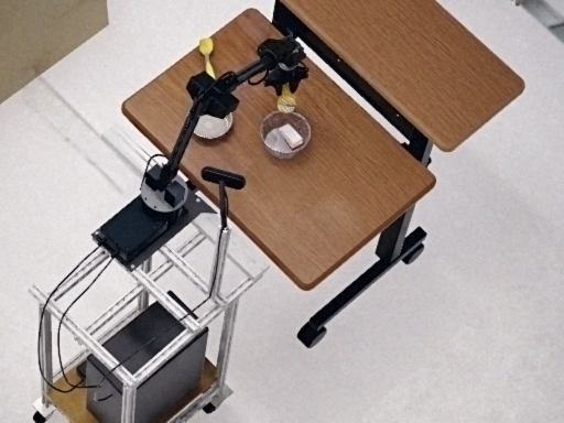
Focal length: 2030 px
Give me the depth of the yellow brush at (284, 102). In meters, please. 4.48 metres
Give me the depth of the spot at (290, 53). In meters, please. 4.32 metres
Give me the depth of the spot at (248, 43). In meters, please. 4.66 metres
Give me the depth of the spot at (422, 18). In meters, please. 4.58 metres
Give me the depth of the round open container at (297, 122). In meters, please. 4.55 metres
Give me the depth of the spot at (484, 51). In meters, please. 4.55 metres
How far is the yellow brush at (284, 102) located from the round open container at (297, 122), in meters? 0.08 metres
